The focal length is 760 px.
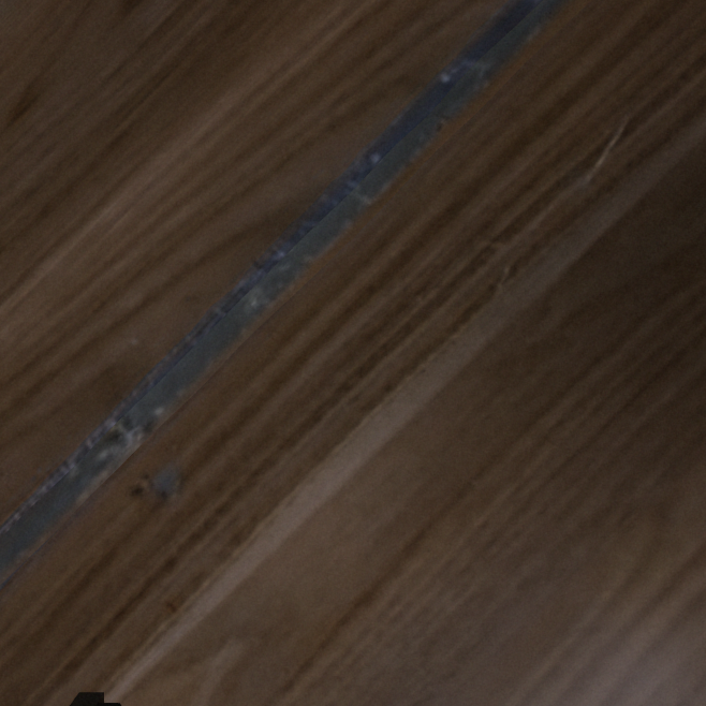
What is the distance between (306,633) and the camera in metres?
0.29

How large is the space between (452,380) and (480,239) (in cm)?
5.7

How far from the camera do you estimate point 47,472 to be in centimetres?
34.3

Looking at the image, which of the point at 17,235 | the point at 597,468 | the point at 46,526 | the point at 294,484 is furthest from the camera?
the point at 17,235

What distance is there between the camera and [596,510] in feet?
0.88

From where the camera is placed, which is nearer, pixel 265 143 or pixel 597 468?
pixel 597 468

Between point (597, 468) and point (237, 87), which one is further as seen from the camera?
point (237, 87)

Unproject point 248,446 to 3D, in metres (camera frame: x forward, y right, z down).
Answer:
(0.314, -0.042, 0.037)

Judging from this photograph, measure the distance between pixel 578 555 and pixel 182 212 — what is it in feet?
0.72

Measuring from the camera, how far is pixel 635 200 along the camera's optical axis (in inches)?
11.06

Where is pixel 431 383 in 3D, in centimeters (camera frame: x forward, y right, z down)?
(29.4, 3.1, 1.1)

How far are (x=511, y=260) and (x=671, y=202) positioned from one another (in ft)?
0.21

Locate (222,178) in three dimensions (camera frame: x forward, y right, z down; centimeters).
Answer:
(34.2, -5.9, -8.0)

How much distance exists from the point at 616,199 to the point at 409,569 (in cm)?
16.0

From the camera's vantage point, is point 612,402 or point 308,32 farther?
point 308,32

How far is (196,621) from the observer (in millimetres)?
308

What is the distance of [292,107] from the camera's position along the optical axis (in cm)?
33.7

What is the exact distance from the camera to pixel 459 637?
0.903 ft

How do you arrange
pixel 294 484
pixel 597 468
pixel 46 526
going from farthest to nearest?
pixel 46 526 → pixel 294 484 → pixel 597 468

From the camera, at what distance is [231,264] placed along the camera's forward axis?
33.3cm

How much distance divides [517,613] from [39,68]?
0.35 metres

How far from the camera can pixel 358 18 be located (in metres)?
0.34

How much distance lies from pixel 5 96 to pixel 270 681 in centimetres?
31.5
